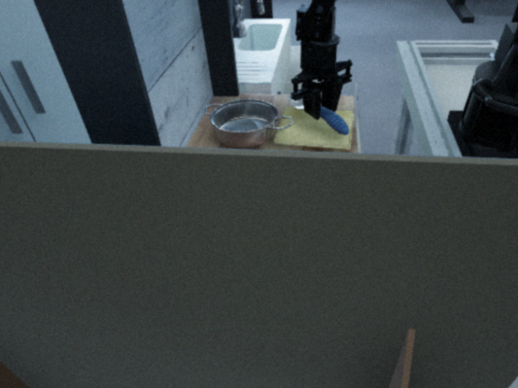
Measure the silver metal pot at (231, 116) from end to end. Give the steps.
Physical size ≈ 9.7 cm
Edge pixels: (214, 128), (281, 116)
Size in the image = √((281 − 214)² + (128 − 116)²) = 68 px
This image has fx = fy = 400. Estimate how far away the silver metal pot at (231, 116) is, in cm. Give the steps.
Depth = focal length × physical size / size in the image = 400 × 9.7 / 68 = 57.1 cm
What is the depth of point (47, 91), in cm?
105.6
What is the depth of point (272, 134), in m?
0.581
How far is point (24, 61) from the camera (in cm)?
97.5
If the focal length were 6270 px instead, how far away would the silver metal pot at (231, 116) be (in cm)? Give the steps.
Depth = focal length × physical size / size in the image = 6270 × 9.7 / 68 = 894.4 cm
